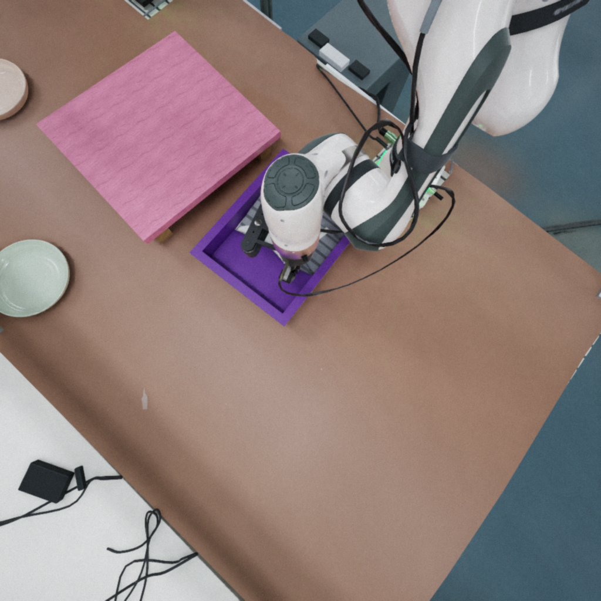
[request] Is it the case that the green plate located at (33,289) is closer to the camera than point (246,94)?
[reply] yes
[request] What's the distance from my viewpoint to the power adapter located at (40,480)?
[reply] The power adapter located at (40,480) sits about 23.6 in away.
[request] distance from camera to the pink board located at (172,140)?
[reply] Around 26.7 in.
